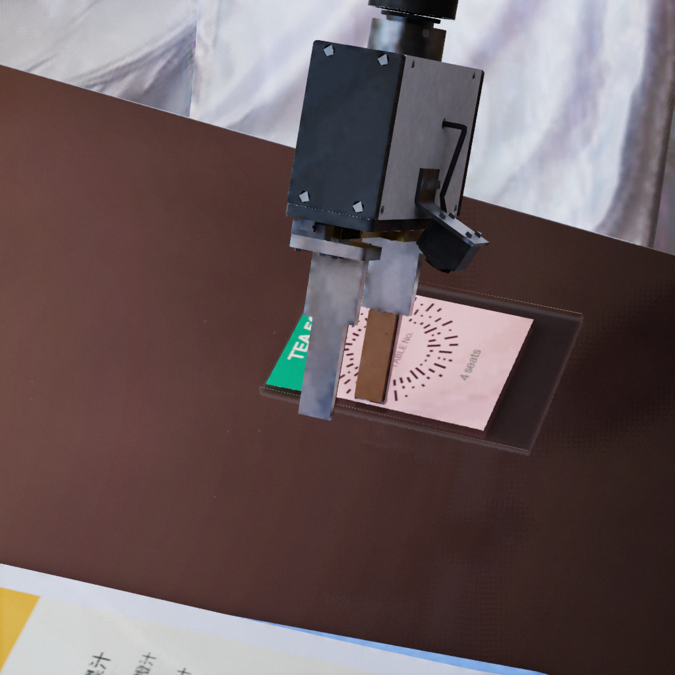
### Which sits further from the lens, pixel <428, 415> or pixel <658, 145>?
Pixel <658, 145> is more distant.

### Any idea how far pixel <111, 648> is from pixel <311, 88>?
About 281 millimetres, straight-line.

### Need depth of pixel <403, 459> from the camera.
Approximately 1142 millimetres.

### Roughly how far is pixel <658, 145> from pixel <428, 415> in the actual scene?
Best guess: 551 millimetres.

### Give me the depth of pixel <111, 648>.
About 1064 millimetres.

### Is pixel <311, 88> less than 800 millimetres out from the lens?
No

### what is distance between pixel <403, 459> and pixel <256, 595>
I'd say 112 millimetres.

